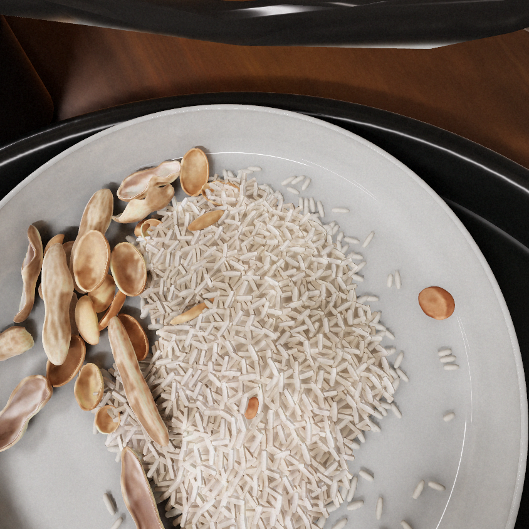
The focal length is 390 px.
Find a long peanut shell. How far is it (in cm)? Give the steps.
Position in the image: (139, 388)
Opposite edges: (108, 321), (159, 444)
Size in pixels = sqrt((159 - 108)^2 + (444 - 321)^2) = 133 px
Real size ≈ 4.4 cm
Distance = focal length * real size / size in pixels = 390 * 4.4 / 133 = 12.9 cm
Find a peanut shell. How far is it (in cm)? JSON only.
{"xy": [3, 342], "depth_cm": 13.0}
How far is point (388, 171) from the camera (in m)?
0.14
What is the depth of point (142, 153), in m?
0.15
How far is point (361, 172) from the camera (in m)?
0.14
